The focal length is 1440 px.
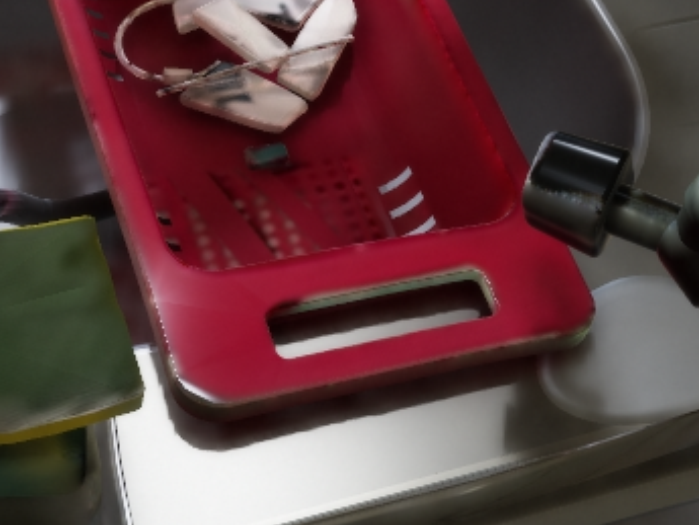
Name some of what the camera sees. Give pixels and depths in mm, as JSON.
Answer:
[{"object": "tap knob", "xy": [566, 199], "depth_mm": 557}]

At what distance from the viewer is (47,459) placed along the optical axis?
19.16 inches

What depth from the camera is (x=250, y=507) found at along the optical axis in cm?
57.9

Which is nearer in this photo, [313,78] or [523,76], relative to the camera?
[313,78]

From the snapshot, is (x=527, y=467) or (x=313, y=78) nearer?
(x=527, y=467)

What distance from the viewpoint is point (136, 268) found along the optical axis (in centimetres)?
62.5

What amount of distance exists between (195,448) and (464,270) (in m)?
0.15

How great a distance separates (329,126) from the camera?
0.79 metres

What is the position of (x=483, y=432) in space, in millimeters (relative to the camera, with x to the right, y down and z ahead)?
(57, 73, 616)

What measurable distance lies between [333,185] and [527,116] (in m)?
0.16

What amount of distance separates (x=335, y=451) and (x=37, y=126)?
0.36 metres

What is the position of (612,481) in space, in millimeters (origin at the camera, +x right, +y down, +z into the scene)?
(110, 91, 598)

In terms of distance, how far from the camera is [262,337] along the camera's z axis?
608 mm

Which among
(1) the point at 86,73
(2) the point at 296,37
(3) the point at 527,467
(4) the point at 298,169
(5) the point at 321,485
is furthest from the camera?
(2) the point at 296,37

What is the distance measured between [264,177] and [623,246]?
192 mm

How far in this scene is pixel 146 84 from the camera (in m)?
0.79

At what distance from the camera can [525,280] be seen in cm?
64.8

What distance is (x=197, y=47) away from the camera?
0.81 meters
